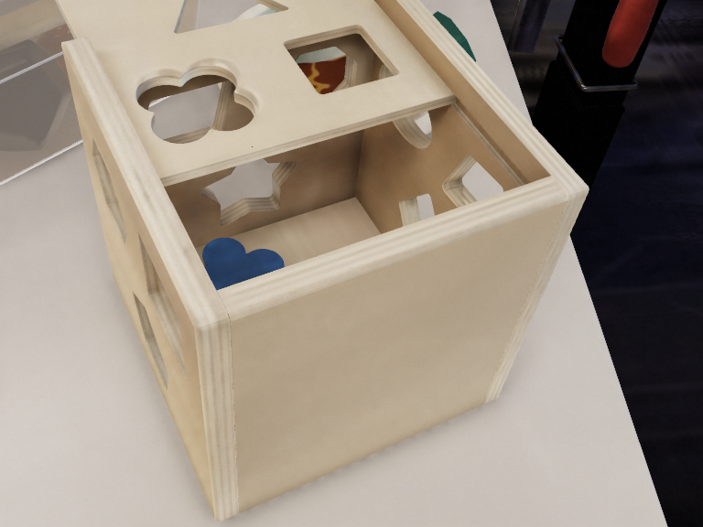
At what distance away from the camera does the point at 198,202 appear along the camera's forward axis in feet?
1.27

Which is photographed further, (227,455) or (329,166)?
(329,166)

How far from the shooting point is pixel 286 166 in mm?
406

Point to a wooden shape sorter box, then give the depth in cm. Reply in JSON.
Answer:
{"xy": [389, 324], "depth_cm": 28.2}

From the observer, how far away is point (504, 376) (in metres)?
0.37

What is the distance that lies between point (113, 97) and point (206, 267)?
92 mm

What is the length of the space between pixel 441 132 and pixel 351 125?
0.05 metres

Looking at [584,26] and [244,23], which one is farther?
[584,26]

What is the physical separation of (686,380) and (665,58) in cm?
84.6

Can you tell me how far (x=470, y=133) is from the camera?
0.32 meters

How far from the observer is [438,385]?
34.2 cm

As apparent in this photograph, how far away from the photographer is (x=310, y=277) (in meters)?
0.24

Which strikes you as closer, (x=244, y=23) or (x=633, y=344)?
(x=244, y=23)

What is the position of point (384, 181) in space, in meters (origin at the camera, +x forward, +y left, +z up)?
(0.403, -0.016, 0.040)

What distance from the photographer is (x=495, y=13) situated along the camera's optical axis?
6.205 ft

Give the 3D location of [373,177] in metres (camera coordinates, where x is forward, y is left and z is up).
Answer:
(0.413, -0.011, 0.043)

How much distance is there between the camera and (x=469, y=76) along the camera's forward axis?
31.0cm

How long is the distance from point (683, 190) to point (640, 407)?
0.51 m
